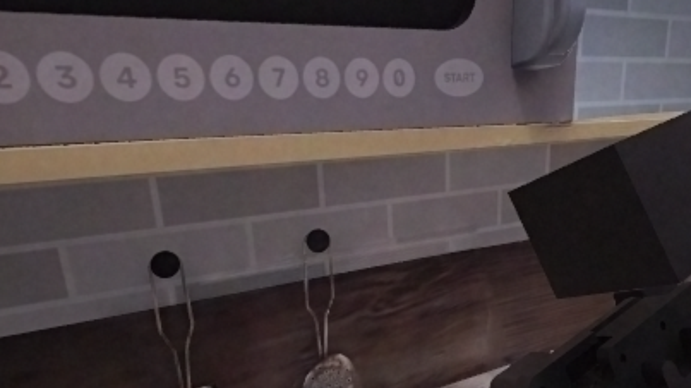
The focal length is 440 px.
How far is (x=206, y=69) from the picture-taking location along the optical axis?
0.152 m

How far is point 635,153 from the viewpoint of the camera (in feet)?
0.243

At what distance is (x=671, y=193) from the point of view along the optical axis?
2.94 inches

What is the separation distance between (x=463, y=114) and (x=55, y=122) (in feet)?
0.487

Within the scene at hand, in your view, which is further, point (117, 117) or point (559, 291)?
point (117, 117)

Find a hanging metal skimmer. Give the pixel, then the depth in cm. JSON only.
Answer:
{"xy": [330, 364], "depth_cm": 33.9}

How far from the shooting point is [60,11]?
0.467ft

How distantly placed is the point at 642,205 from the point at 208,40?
0.133m

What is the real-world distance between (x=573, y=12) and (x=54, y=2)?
178mm

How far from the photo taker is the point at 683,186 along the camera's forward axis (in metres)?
0.077

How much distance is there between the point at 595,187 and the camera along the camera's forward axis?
0.077 meters

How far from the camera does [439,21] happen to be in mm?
192

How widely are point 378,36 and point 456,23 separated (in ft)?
0.135

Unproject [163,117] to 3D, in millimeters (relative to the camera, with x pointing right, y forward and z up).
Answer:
(-59, 148, 23)

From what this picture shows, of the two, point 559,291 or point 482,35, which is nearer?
point 559,291

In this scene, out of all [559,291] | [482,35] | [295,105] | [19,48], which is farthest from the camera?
[482,35]

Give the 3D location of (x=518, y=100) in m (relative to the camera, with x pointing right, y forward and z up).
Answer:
(0.078, 0.203, 0.040)

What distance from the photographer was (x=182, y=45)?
0.149 meters
